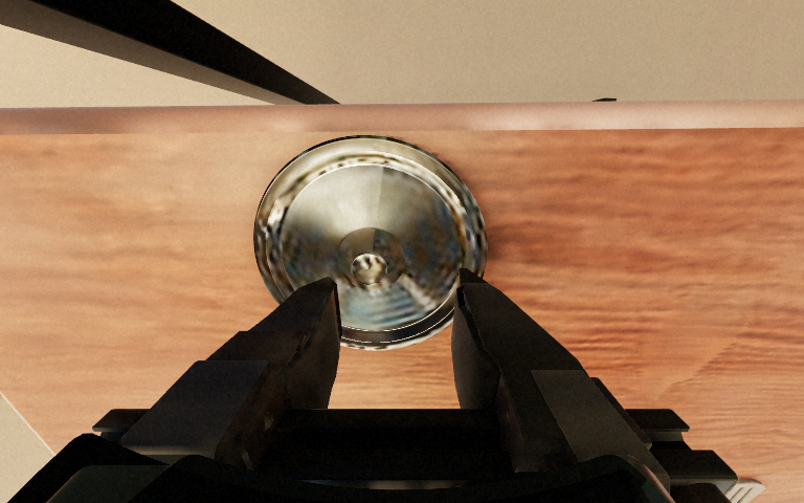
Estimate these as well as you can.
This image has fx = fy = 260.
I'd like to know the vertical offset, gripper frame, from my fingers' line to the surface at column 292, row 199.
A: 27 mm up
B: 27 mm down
A

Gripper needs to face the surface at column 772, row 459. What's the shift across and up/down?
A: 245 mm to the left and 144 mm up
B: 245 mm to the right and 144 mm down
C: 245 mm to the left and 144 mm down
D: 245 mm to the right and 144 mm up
B

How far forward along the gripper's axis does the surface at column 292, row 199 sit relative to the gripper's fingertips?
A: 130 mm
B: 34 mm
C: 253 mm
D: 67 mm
B

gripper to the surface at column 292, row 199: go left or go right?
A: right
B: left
B

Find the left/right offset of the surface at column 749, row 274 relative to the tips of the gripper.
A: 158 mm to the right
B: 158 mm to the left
A

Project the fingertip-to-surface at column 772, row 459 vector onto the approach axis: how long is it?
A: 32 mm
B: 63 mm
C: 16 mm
A

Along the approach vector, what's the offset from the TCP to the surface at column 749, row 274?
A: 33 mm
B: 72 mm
A

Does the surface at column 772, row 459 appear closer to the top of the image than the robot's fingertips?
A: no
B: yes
A

